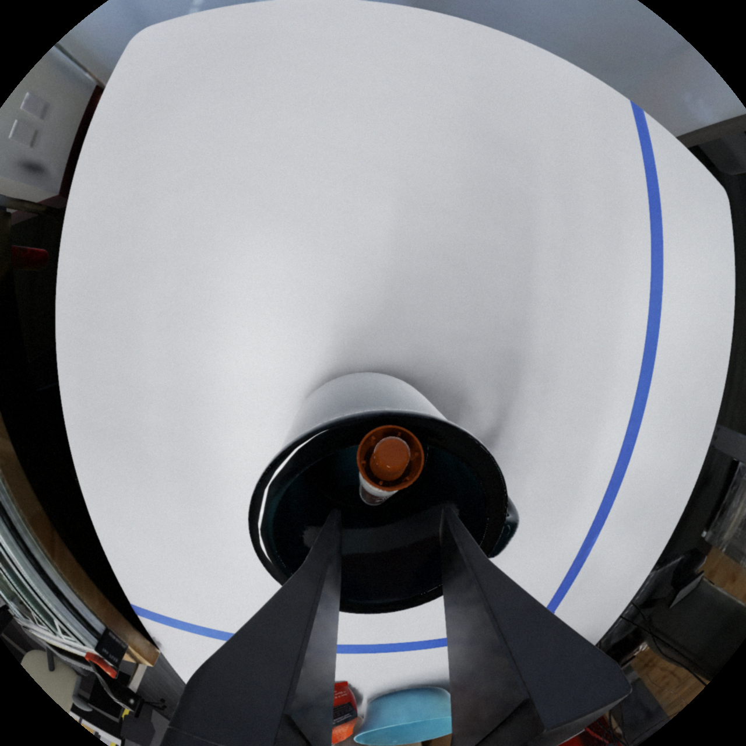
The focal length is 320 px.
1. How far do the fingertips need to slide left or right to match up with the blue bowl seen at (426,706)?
6.5 centimetres right
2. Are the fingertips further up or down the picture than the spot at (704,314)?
down
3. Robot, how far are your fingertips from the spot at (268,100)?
24.8 centimetres
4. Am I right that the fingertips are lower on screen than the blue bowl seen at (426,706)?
no
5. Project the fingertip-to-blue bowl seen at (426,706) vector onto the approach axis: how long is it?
7.3 centimetres
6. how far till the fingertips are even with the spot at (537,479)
11.4 centimetres
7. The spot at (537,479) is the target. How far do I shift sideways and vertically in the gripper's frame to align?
12.6 centimetres right and 5.6 centimetres down
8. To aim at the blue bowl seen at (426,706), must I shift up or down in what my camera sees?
down
